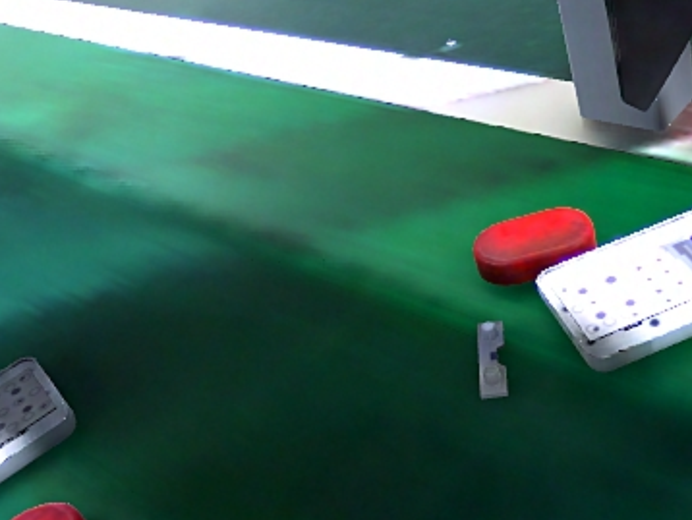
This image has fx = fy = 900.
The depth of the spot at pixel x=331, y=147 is 54.2 cm.
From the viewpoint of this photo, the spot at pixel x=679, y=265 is 36.1 cm away.
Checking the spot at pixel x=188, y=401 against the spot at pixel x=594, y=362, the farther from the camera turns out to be the spot at pixel x=188, y=401.
